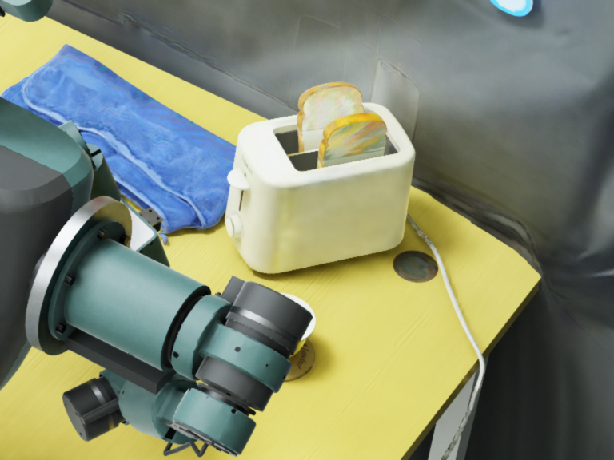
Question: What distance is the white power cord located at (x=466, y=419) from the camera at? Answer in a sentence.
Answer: The z-distance from the camera to the white power cord located at (x=466, y=419) is 2.86 m.

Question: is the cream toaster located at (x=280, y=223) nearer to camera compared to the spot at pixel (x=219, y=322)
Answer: Nope

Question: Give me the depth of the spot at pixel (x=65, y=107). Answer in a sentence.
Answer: The z-distance from the camera to the spot at pixel (x=65, y=107) is 3.08 m.

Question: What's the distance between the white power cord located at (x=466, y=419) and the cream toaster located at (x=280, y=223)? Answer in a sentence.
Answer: The cream toaster located at (x=280, y=223) lies at a distance from the white power cord located at (x=466, y=419) of about 0.34 m.

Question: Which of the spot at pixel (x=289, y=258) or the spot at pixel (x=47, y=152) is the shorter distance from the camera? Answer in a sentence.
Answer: Comparing the spot at pixel (x=289, y=258) with the spot at pixel (x=47, y=152), the nearer to the camera is the spot at pixel (x=47, y=152).

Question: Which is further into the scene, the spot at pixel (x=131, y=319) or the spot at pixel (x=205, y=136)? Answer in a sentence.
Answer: Of the spot at pixel (x=131, y=319) and the spot at pixel (x=205, y=136), the one with the larger depth is the spot at pixel (x=205, y=136).

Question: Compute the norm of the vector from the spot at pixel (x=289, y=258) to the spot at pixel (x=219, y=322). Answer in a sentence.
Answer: Going straight from the spot at pixel (x=289, y=258) to the spot at pixel (x=219, y=322) covers 0.73 m.

